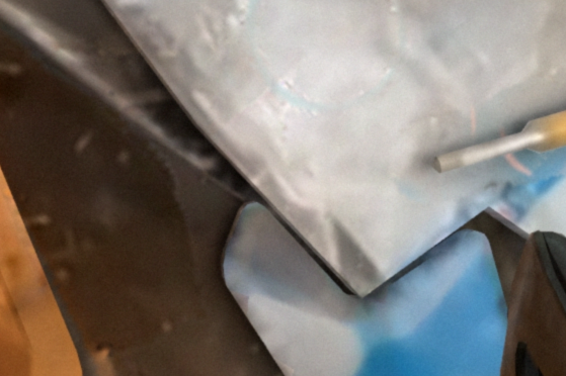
* **pixel 203,0 forward distance from tips along the approach axis:** 17.0 cm
* **lateral move to align with the yellow green screwdriver:** Right: 10.1 cm
* **the yellow green screwdriver forward distance from tips along the approach axis:** 14.3 cm
* **forward gap from fingertips along the approach axis to pixel 368,255:** 12.0 cm
